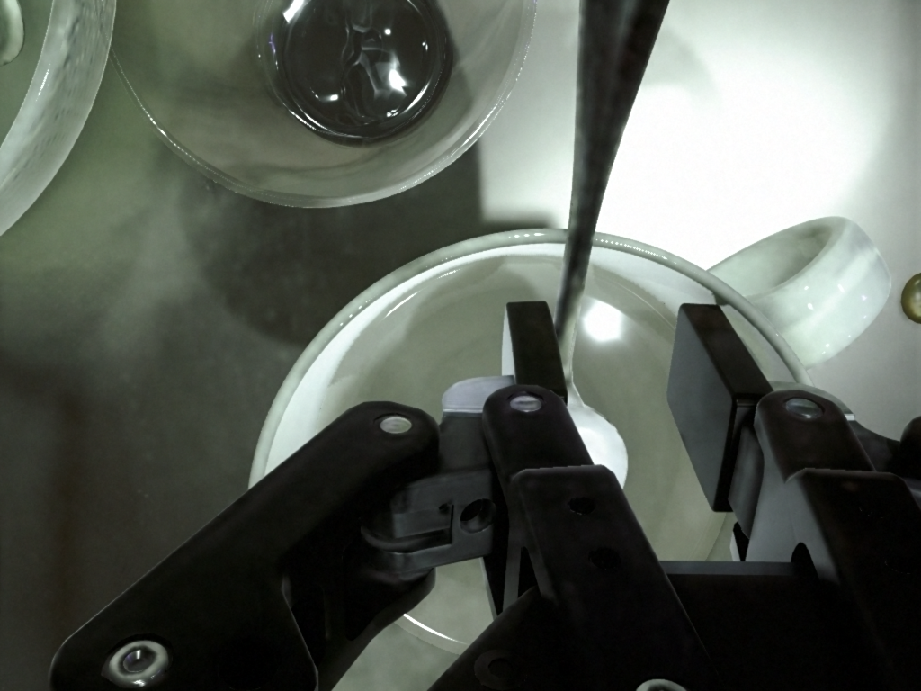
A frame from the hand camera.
Input: Pixel [301, 336] right of the gripper? Return JSON.
Output: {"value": false}
Input: Distance of pixel [197, 451] from the gripper fingertips? I need it in cm. Return JSON.
Output: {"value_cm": 12.5}
Input: fingertips to pixel [394, 629] under 4.5 centimetres? Return JSON.
Output: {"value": false}
Input: What distance separates pixel [301, 336] from the camera? I need it in cm. Return JSON.
Output: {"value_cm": 23.8}
